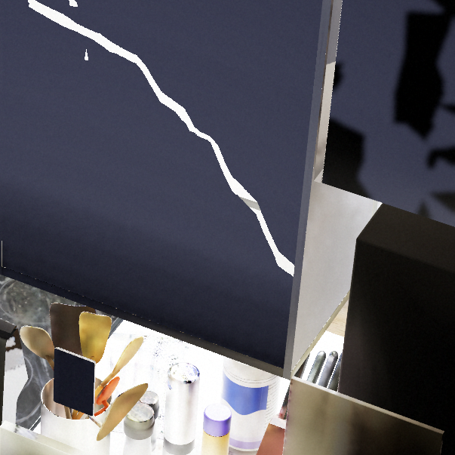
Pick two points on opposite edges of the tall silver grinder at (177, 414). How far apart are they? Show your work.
True size ≈ 5.8 cm
Edges: (164, 414), (196, 416)
Apparent size = √((196 - 164)² + (416 - 414)²) = 32 px
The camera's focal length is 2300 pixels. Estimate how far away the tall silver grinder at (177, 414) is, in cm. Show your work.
Distance = focal length · true size / apparent size = 2300 · 5.8 / 32 = 416.9 cm
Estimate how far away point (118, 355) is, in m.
4.42
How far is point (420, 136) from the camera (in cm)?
327.6
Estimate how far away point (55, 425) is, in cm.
407.1
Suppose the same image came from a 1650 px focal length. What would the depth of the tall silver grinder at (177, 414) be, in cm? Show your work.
Distance = focal length · true size / apparent size = 1650 · 5.8 / 32 = 299.1 cm
